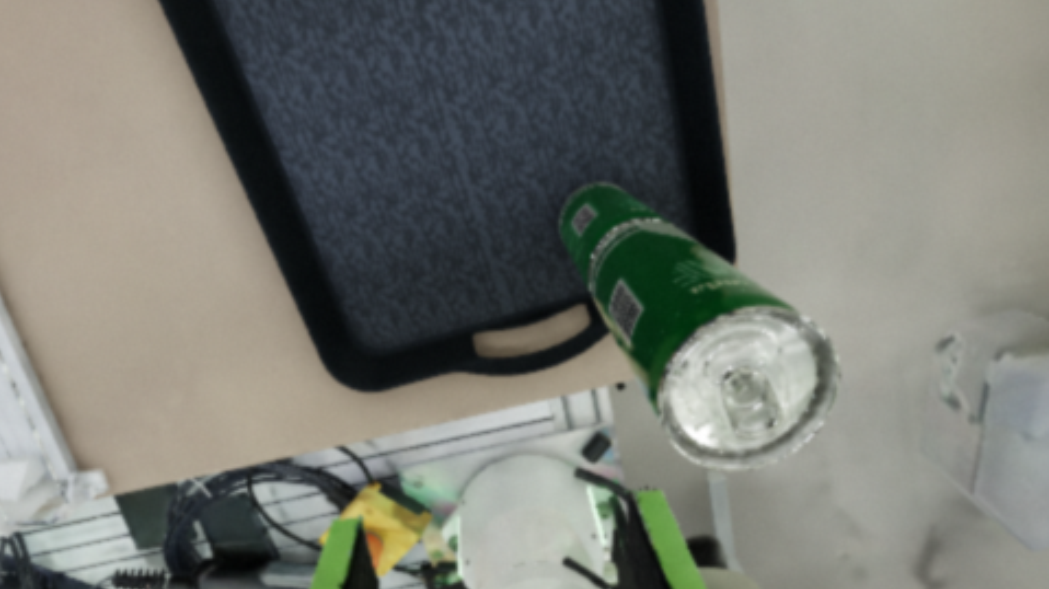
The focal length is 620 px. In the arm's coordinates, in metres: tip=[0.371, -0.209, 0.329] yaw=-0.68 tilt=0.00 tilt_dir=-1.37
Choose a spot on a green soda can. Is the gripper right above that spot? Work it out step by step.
Green soda can: pixel (774, 393)
Going straight down, the gripper lands at: (490, 260)
Gap right in the picture ≈ 0.082 m
Gap up in the picture ≈ 0.018 m (measured parallel to the ground, though from here the point appears below the landing spot)
Picture right, in the arm's axes = (cos(yaw), sin(yaw)) = (cos(-0.68), sin(-0.68)) = (0.778, -0.629)
Picture up, in the arm's axes = (-sin(yaw), cos(yaw)) = (0.629, 0.778)
Move = gap right * picture right + gap up * picture up = 0.082 * (0.778, -0.629) + 0.018 * (0.629, 0.778) = (0.075, -0.038) m
Goal = tip + move = (0.371, -0.209) + (0.075, -0.038) = (0.446, -0.247) m
Distance to move = sqrt(0.075^2 + (-0.038)^2) = 0.084 m
Lined up (within 0.02 m)? 0.084 >= 0.02, so no
